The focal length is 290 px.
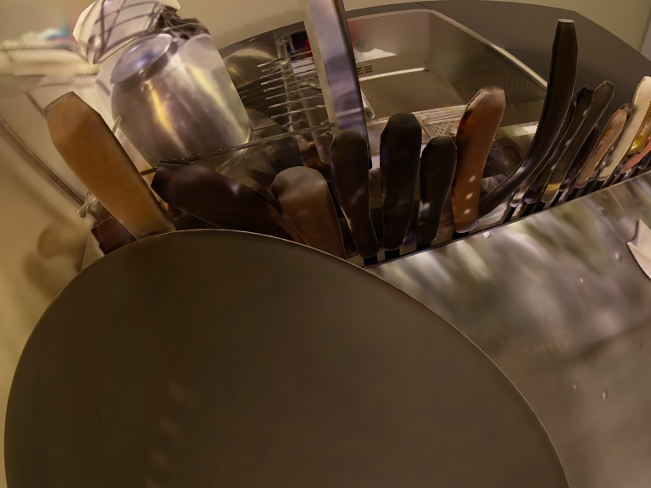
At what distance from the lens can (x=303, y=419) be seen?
0.07m

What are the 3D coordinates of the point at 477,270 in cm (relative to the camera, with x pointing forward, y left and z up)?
(21.0, -12.1, -2.1)

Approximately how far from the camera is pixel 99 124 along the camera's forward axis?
88 millimetres

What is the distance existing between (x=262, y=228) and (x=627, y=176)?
494 mm

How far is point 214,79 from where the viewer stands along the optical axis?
0.31 m

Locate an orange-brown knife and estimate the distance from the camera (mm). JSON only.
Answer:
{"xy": [487, 107], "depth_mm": 128}

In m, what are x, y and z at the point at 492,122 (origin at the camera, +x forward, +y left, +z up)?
(0.139, -0.096, 0.070)

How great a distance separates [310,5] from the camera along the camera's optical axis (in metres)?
0.14

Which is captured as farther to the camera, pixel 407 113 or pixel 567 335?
pixel 567 335

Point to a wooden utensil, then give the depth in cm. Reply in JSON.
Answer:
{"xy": [81, 151], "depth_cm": 9.1}

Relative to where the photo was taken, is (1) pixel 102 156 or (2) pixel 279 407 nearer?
(2) pixel 279 407

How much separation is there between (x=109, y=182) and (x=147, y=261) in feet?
0.15

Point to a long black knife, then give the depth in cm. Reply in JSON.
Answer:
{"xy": [563, 84], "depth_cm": 11.5}

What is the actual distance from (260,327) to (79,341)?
99 millimetres

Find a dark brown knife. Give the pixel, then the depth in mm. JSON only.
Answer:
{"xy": [395, 143], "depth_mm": 144}

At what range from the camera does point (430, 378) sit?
0.07 metres

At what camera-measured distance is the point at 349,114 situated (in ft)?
0.65

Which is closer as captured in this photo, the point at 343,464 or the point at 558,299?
the point at 343,464

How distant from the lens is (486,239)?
8.72 inches

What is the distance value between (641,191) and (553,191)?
162 mm

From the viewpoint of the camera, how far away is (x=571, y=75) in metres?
0.11
